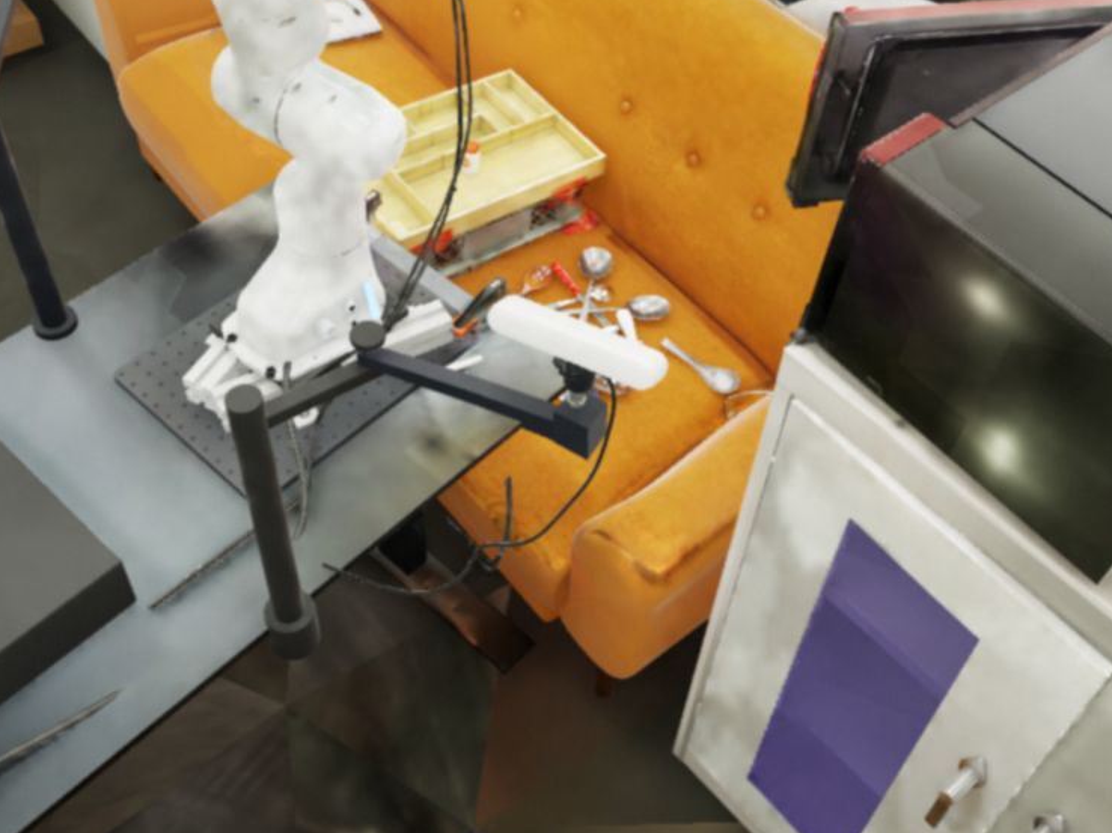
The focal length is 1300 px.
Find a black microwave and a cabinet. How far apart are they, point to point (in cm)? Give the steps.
Black microwave: at (1069, 152), depth ≈ 123.3 cm
Cabinet: at (846, 668), depth ≈ 164.5 cm
Offset in the image plane ≈ 60.4 cm
Depth offset = 164.5 − 123.3 = 41.2 cm
Straight-line distance = √(offset in the image plane² + depth offset²) = √(60.4² + 41.2²) = 73.1 cm
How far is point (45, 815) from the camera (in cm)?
137.3
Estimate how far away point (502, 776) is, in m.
2.188
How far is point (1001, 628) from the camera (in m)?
1.355
